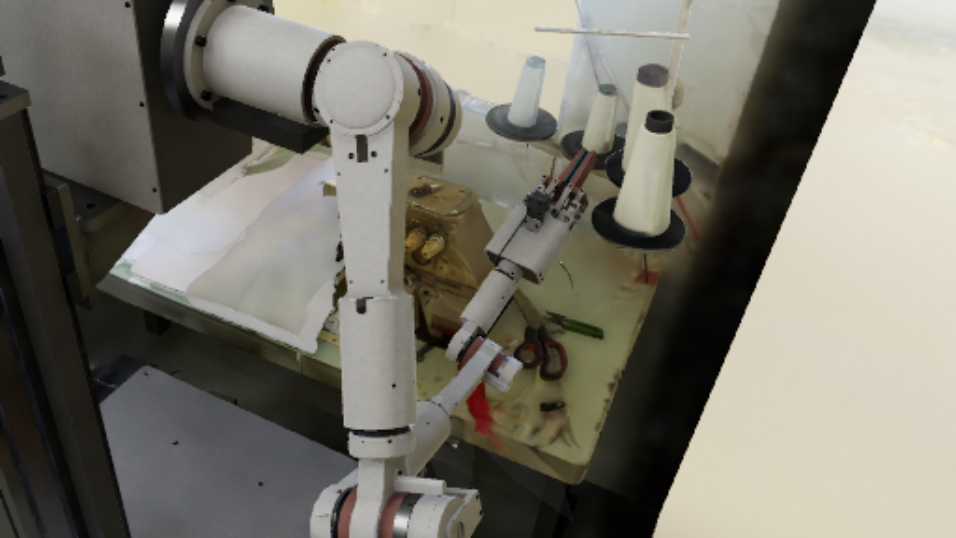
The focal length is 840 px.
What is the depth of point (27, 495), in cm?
103.7
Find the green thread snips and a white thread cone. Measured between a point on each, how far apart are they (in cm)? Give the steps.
Green thread snips: at (564, 324), depth ≈ 140.8 cm
White thread cone: at (531, 101), depth ≈ 141.5 cm
Offset across the image ≈ 38.0 cm
Depth offset = 141.5 - 140.8 = 0.7 cm
Distance = √(offset across the image² + depth offset²) = √(38.0² + 0.7²) = 38.0 cm
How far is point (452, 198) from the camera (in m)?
1.30
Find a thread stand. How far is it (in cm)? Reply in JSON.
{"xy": [674, 232], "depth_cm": 117.8}
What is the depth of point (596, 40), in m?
1.47
